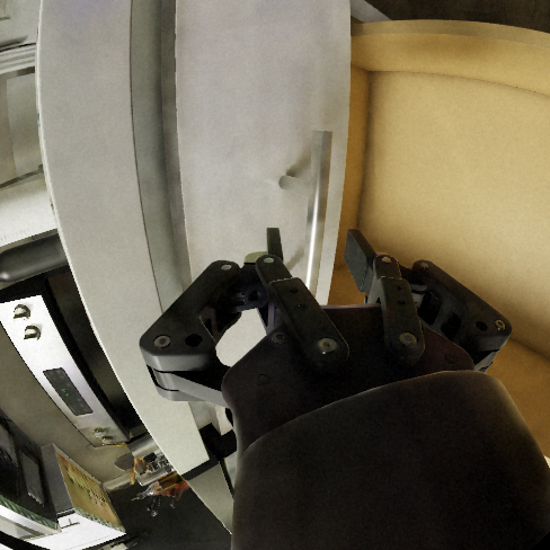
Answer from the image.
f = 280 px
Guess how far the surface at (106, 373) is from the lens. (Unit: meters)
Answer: Close to 0.762 meters.
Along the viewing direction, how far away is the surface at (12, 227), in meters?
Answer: Around 0.334 meters.
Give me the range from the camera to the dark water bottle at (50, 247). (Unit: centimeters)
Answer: Estimated at 48.5 centimeters.
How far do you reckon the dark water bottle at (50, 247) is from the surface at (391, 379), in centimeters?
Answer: Best guess: 67.9 centimeters.
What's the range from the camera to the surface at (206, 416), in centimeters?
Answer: The camera is 28.8 centimeters from the surface at (206, 416).
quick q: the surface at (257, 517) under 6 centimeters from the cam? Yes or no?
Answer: yes
